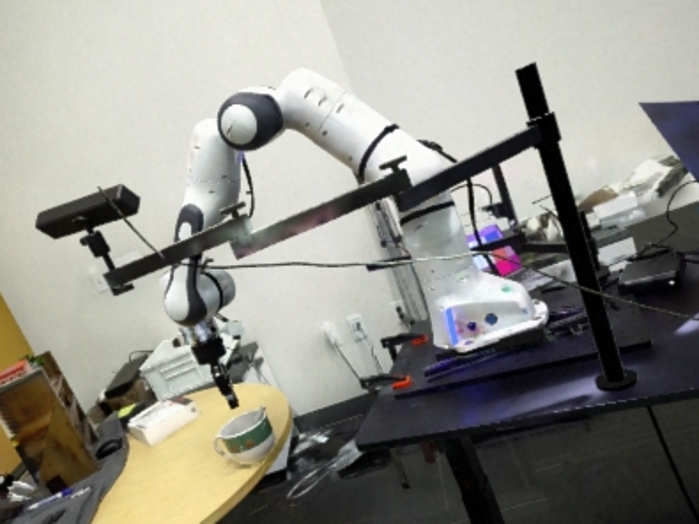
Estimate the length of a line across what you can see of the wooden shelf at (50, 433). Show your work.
True span: about 35.0 cm
Edge pixels: (19, 377), (77, 482)
Span in the image = sqrt((77 - 19)^2 + (482 - 377)^2) = 120 px
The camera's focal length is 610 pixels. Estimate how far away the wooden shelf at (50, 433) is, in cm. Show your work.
Depth = focal length * true span / span in the image = 610 * 35.0 / 120 = 177.9 cm
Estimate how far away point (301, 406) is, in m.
3.24
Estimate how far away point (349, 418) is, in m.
3.23
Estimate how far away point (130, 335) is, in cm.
324.3
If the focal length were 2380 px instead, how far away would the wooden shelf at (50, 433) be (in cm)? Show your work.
Depth = focal length * true span / span in the image = 2380 * 35.0 / 120 = 694.2 cm
